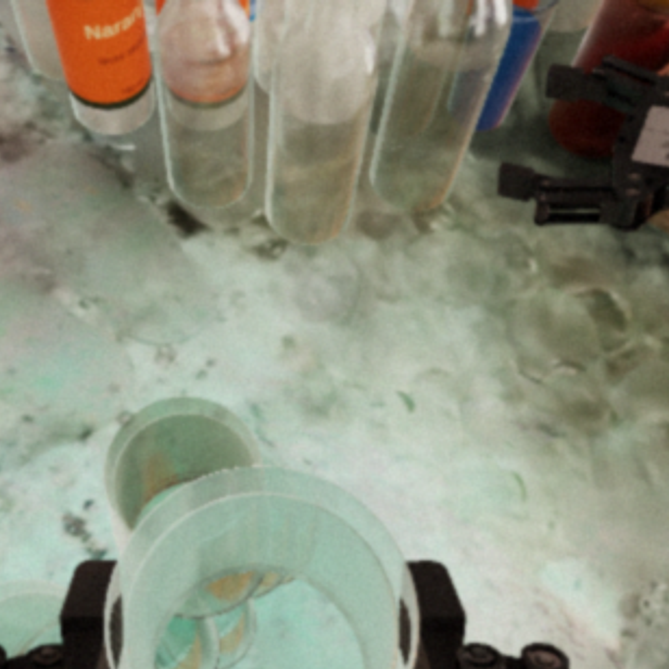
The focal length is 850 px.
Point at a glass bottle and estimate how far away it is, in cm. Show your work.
Pixel: (326, 94)
Endpoints: (269, 118), (368, 125)
Size in the image = sqrt((368 - 269)^2 + (125 - 118)^2) = 99 px
True size: about 6.8 cm
Distance = focal length * true size / size in the image = 850 * 6.8 / 99 = 58.4 cm
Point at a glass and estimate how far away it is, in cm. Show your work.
Pixel: (253, 609)
Endpoints: (104, 613), (418, 610)
Size in the image = sqrt((418 - 104)^2 + (613 - 610)^2) = 314 px
True size: about 5.1 cm
Distance = focal length * true size / size in the image = 850 * 5.1 / 314 = 13.8 cm
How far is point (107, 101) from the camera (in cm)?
69.0
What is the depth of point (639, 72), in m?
0.467
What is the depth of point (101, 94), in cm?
68.3
